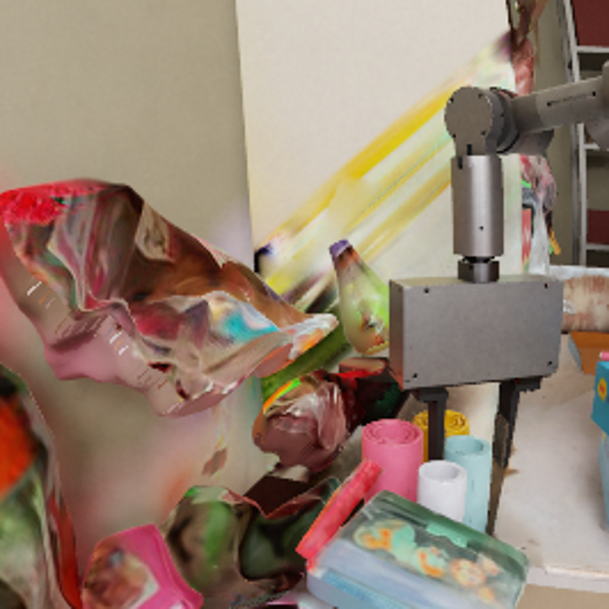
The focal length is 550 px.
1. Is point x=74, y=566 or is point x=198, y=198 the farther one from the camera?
point x=198, y=198
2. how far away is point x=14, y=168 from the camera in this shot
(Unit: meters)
0.389 m
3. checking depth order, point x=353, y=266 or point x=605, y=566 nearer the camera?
point x=605, y=566
